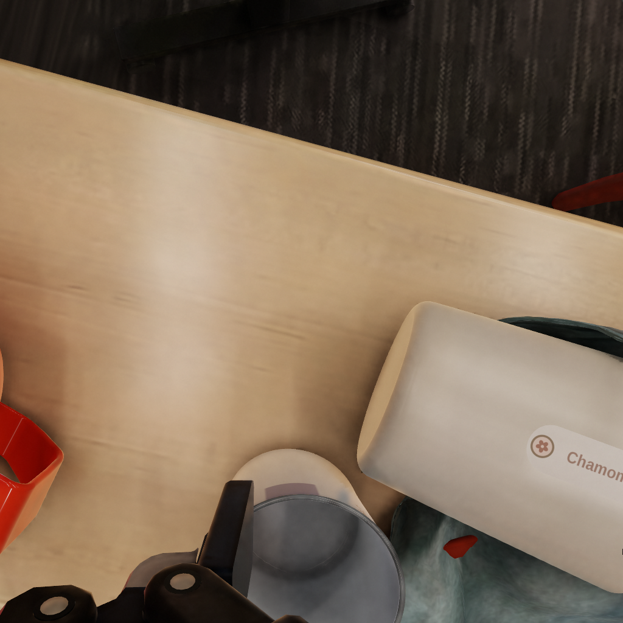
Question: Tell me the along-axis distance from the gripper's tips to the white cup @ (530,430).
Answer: about 8 cm

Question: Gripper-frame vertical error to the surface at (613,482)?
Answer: down by 3 cm

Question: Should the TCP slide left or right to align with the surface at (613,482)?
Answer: right

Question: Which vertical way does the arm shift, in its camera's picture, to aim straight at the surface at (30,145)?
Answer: up

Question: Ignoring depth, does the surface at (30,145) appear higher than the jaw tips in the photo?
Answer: yes

